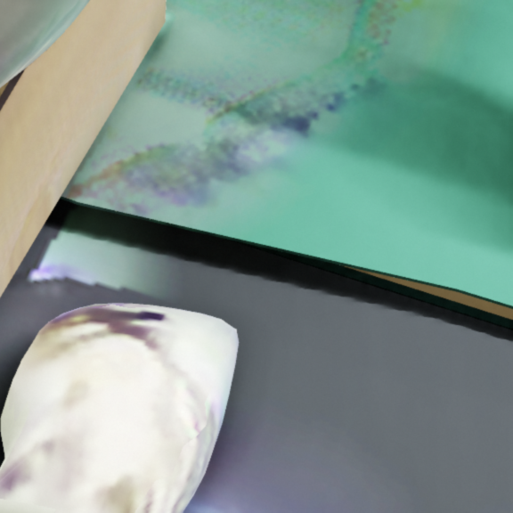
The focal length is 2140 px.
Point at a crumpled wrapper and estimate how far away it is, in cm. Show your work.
Pixel: (80, 406)
Endpoints: (8, 392), (214, 444)
Span in pixels = √((214 - 8)² + (444 - 392)²) = 212 px
Physical span ≈ 8.4 cm
Depth = focal length × physical span / span in pixels = 2140 × 8.4 / 212 = 84.8 cm
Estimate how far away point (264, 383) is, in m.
0.877
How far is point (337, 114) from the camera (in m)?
0.919
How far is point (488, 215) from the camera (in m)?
0.891
